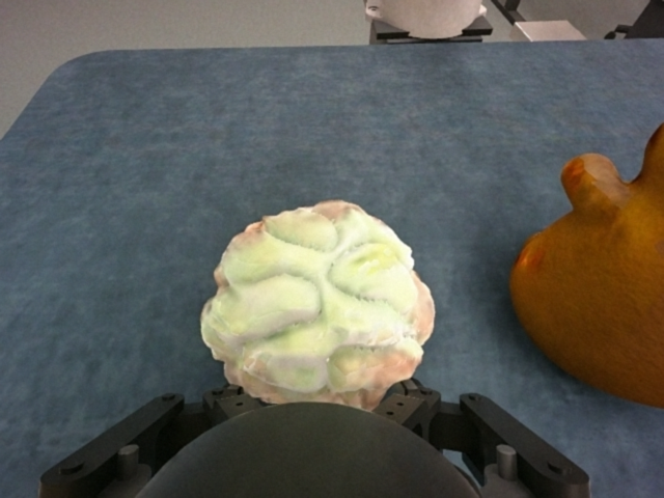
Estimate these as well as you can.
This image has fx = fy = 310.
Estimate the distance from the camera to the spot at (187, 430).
12.3cm
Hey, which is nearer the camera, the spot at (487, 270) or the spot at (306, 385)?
the spot at (306, 385)
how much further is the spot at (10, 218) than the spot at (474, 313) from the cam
4.6cm
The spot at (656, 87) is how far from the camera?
38.0cm
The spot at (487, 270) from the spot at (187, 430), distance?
22.3cm
